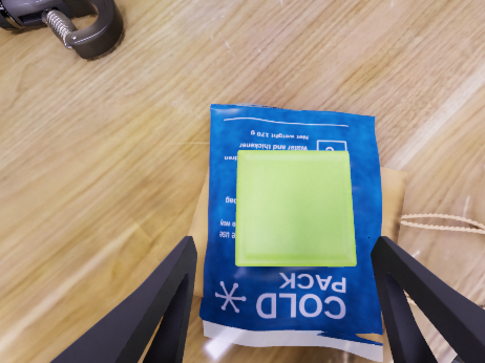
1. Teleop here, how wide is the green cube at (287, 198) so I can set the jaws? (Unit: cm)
5.3cm
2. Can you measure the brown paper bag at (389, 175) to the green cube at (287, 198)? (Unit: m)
0.108m
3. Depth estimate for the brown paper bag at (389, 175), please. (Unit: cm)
18.3cm
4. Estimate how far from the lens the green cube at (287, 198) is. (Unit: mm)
116mm
